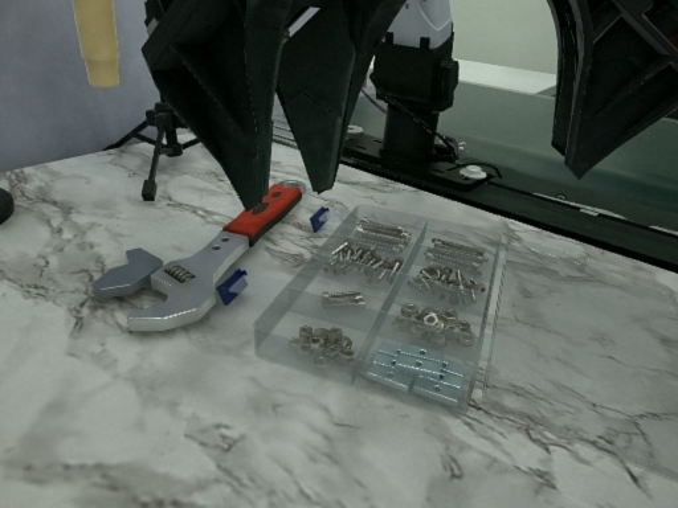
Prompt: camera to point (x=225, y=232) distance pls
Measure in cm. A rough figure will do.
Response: 40 centimetres

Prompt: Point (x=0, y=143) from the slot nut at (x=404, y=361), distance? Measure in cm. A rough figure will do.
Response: 50 centimetres

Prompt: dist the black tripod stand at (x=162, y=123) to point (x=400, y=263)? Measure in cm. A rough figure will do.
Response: 30 centimetres

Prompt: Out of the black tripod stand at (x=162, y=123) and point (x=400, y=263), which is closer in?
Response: point (x=400, y=263)

